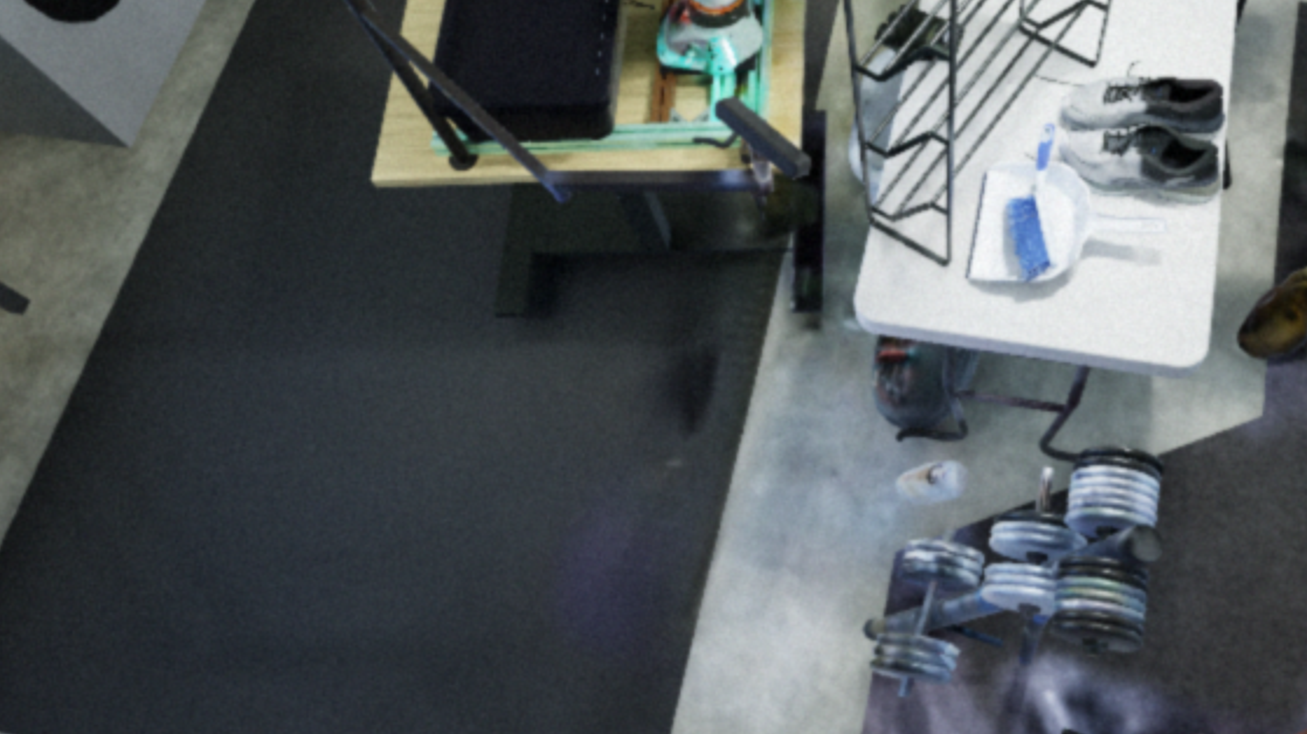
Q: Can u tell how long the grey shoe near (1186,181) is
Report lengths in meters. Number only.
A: 0.28
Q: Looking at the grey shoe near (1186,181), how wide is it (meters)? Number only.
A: 0.12
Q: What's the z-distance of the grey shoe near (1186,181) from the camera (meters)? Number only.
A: 1.95
